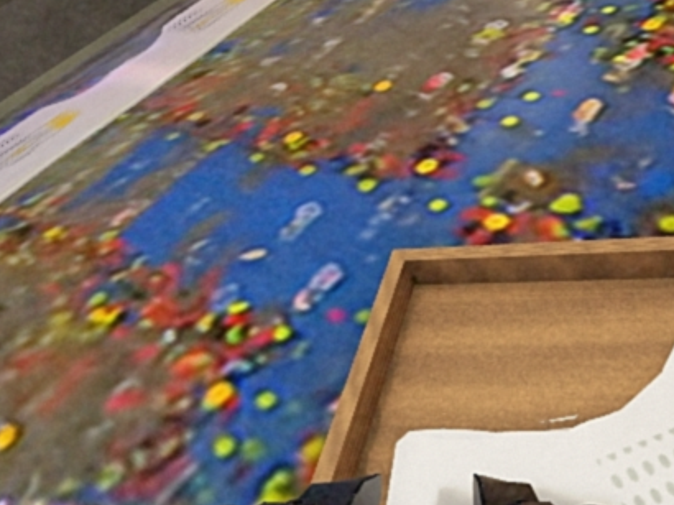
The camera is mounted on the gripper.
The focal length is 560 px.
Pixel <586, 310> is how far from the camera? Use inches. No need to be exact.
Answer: The camera is separated from pixel <586, 310> by 9 in.
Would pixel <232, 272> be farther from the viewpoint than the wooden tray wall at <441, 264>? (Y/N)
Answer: Y
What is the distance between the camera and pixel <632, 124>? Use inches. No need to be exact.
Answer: The range from the camera to pixel <632, 124> is 13 in.
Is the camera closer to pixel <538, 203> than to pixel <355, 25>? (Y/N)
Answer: Y
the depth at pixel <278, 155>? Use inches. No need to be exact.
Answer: The depth of pixel <278, 155> is 18 in.
